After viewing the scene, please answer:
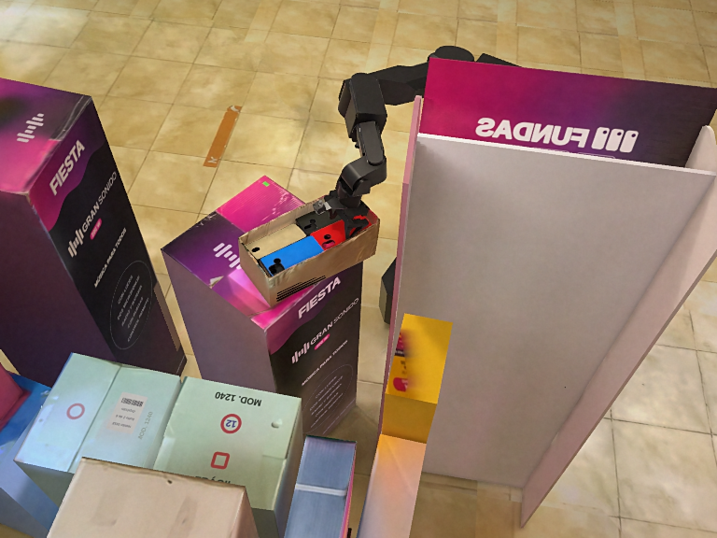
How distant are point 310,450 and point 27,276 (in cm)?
92.3

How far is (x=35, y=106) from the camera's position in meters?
1.727

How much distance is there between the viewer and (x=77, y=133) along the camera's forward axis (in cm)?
172.3

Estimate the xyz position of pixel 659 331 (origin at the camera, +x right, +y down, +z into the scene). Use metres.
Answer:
(0.625, 0.129, 1.421)

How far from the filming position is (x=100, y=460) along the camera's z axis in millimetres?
1412

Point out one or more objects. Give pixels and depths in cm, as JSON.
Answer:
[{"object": "open brown cardboard box", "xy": [315, 265], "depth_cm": 181.3}, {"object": "yellow carton", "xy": [424, 348], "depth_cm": 139.8}]

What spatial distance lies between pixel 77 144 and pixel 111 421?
71.0 cm

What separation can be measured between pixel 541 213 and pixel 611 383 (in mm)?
552

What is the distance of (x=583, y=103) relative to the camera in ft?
4.482

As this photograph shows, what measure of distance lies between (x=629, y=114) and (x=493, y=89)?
10.92 inches

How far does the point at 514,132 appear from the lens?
1426 millimetres

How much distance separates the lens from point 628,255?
1.464 meters

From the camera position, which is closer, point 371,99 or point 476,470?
point 371,99

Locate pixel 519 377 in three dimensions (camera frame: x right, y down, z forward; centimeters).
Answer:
(45.5, 30.8, 193.5)

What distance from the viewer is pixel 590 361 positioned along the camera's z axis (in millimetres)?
1813

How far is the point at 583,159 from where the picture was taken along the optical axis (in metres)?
1.276

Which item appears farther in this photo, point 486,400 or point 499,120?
point 486,400

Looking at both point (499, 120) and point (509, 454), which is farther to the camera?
point (509, 454)
